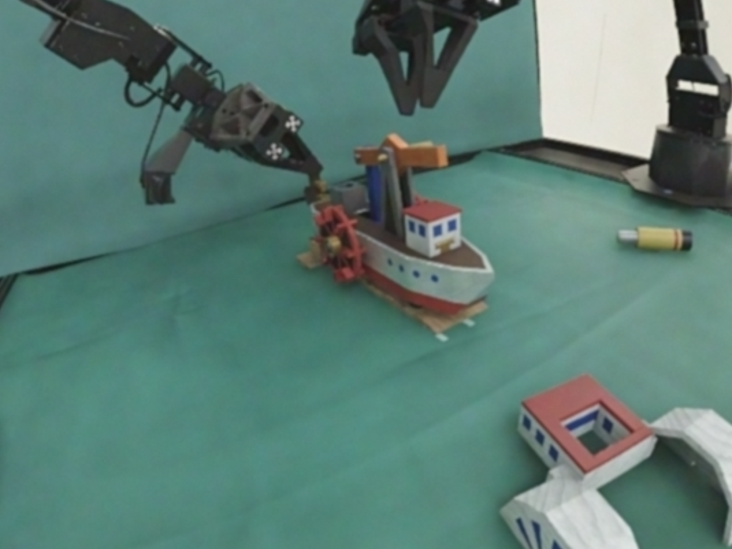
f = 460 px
The yellow cylinder at pixel (639, 237) lies at roughly 0.401 metres from the camera.
The camera is separated from the white boat structure at pixel (564, 546) by 0.136 metres.
From the viewpoint of this photo, the wheelhouse at pixel (446, 225) is 0.324 metres away.
